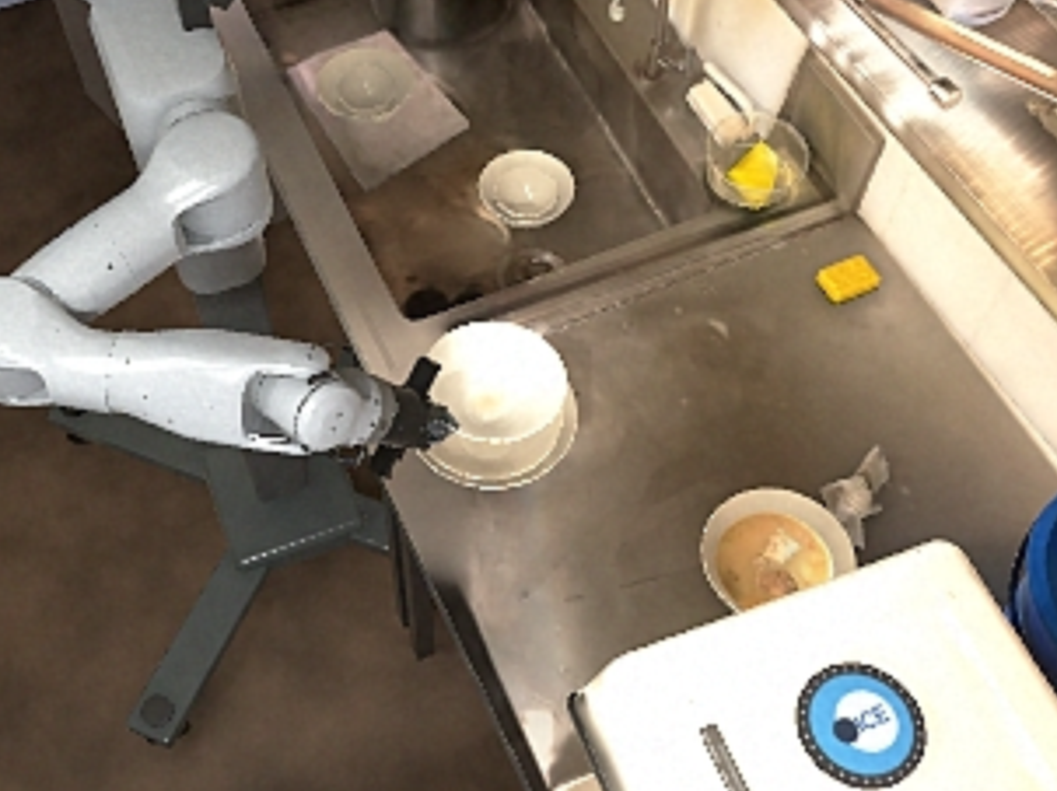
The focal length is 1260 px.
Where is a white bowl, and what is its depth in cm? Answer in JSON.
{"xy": [474, 383], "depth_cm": 155.8}
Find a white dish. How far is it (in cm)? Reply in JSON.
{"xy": [565, 176], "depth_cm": 197.0}
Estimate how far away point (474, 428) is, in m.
1.515
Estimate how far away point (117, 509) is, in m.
2.552
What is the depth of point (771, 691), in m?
0.981
